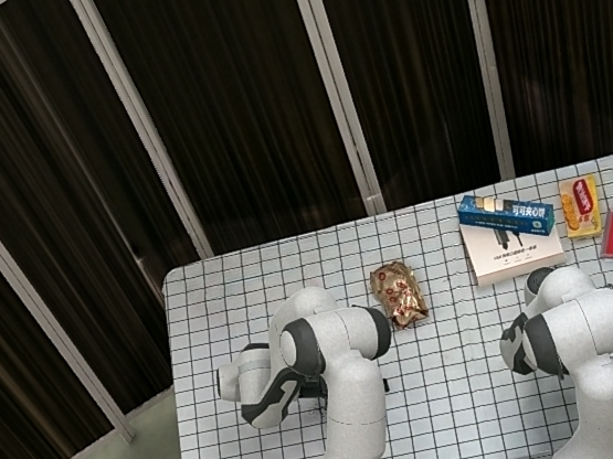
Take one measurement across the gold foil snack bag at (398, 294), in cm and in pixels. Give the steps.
Physical size ≈ 9.6 cm
Opposite edges: (381, 303), (418, 285)
Size in pixels = √((418 − 381)² + (303 − 285)²) = 41 px
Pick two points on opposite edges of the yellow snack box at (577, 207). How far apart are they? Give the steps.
Physical size ≈ 7.9 cm
Opposite edges: (563, 210), (598, 204)
Size in pixels = √((598 − 563)² + (210 − 204)²) = 36 px
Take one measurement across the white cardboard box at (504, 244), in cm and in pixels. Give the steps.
Physical size ≈ 20.3 cm
Opposite edges: (469, 256), (556, 229)
Size in pixels = √((556 − 469)² + (256 − 229)²) = 91 px
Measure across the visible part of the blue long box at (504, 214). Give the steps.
Physical size ≈ 21.9 cm
Opposite edges: (458, 209), (555, 221)
Size in pixels = √((555 − 458)² + (221 − 209)²) = 98 px
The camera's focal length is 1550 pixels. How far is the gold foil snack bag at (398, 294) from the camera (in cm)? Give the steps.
Depth = focal length × physical size / size in pixels = 1550 × 9.6 / 41 = 362.9 cm
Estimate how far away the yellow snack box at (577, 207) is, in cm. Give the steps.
Depth = focal length × physical size / size in pixels = 1550 × 7.9 / 36 = 340.1 cm
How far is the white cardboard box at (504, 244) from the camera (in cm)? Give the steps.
Depth = focal length × physical size / size in pixels = 1550 × 20.3 / 91 = 345.8 cm
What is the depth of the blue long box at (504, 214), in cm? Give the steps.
Depth = focal length × physical size / size in pixels = 1550 × 21.9 / 98 = 346.4 cm
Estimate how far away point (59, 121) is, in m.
3.410
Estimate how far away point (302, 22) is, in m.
3.255
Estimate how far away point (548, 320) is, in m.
2.672
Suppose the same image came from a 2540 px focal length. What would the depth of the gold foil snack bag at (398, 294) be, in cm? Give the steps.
Depth = focal length × physical size / size in pixels = 2540 × 9.6 / 41 = 594.7 cm
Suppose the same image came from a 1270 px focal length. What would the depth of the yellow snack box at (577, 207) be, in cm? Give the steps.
Depth = focal length × physical size / size in pixels = 1270 × 7.9 / 36 = 278.7 cm
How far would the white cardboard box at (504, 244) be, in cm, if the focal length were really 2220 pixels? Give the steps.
Depth = focal length × physical size / size in pixels = 2220 × 20.3 / 91 = 495.2 cm
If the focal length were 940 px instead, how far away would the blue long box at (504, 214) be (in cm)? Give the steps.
Depth = focal length × physical size / size in pixels = 940 × 21.9 / 98 = 210.1 cm
